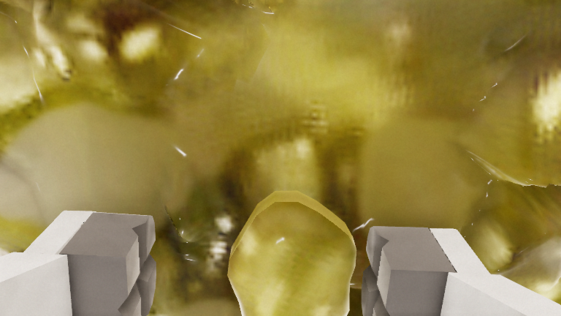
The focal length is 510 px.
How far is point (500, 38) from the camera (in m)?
0.09
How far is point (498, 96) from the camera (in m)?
0.09
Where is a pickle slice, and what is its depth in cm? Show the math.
Pixel: (271, 273)
Endpoints: (230, 253), (356, 253)
Size in the image = 356 - 230 = 126 px
Physical size ≈ 2.2 cm
Depth = focal length * physical size / size in the image = 510 * 2.2 / 126 = 8.9 cm
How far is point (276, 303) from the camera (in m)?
0.09
